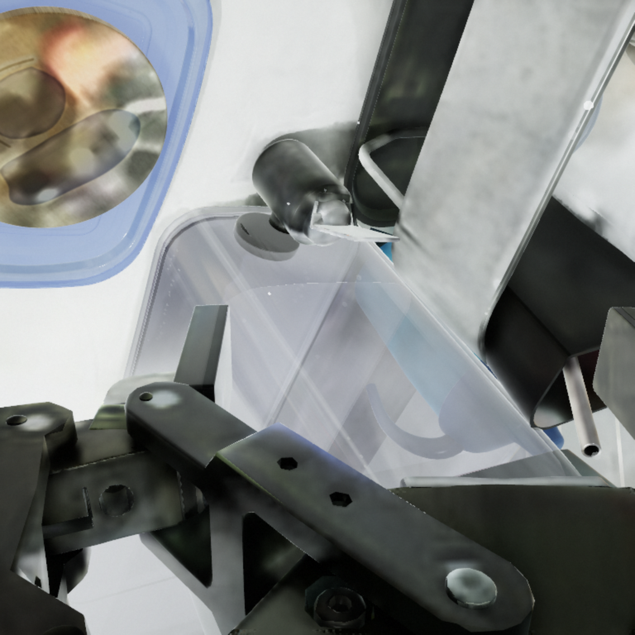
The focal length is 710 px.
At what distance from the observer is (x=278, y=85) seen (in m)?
0.324

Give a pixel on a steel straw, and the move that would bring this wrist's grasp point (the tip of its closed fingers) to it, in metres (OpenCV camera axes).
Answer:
(589, 436), offset (0.068, 0.036, 0.060)

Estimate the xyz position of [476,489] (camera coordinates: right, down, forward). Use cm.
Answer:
(2.2, 2.4, 9.8)

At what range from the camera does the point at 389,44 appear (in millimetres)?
320

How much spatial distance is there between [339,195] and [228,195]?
64mm

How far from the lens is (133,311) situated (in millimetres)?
373

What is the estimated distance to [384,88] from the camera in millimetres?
348

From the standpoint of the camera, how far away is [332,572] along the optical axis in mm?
80

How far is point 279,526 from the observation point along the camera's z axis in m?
0.086

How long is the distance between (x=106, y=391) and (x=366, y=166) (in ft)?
0.644

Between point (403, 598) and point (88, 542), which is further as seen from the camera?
point (88, 542)

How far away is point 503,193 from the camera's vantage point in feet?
0.877

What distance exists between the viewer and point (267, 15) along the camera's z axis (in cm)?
29.8

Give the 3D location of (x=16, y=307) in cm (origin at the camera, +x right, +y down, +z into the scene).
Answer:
(-14.3, -0.5, 33.5)

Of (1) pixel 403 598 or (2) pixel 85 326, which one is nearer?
(1) pixel 403 598

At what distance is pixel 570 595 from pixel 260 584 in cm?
4.1

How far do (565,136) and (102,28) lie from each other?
17.0cm
